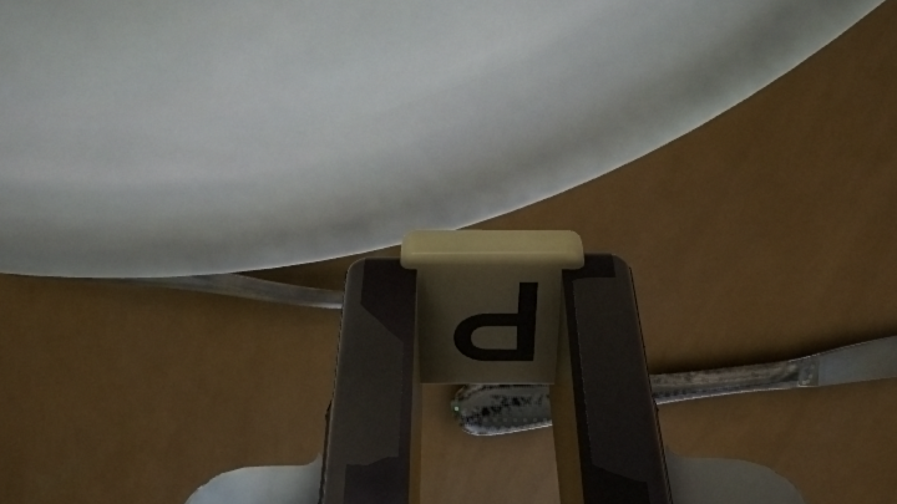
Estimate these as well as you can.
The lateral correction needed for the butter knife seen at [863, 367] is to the right.
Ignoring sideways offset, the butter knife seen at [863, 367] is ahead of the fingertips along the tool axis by 0.183 m.
